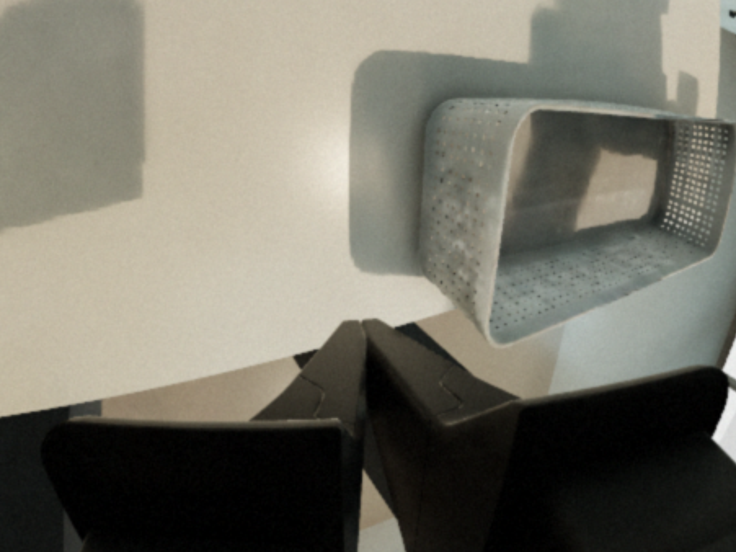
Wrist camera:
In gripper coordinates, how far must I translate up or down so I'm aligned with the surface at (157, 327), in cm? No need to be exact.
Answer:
down 3 cm
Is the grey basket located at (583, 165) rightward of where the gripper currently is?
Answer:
yep
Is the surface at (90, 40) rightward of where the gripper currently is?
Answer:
nope
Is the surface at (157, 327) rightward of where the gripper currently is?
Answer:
nope
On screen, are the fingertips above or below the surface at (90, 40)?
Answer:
below
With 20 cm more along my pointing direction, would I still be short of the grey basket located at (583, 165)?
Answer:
nope
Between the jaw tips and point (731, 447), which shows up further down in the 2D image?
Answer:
point (731, 447)
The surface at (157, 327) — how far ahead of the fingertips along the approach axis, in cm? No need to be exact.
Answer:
7 cm
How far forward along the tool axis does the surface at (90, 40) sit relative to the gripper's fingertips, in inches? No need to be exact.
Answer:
2 in
